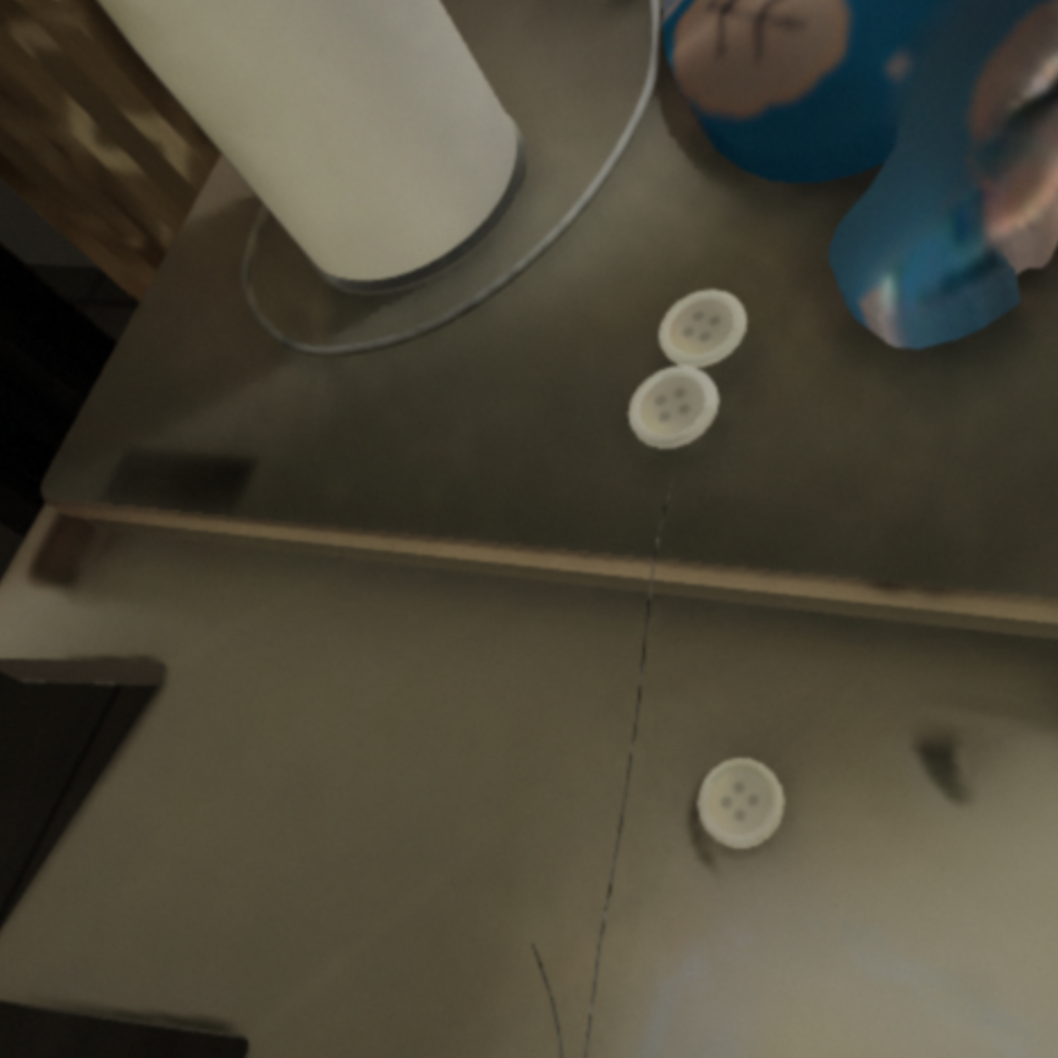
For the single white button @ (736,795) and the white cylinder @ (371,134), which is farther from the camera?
The white cylinder.
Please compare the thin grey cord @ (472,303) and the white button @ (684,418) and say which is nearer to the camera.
The white button.
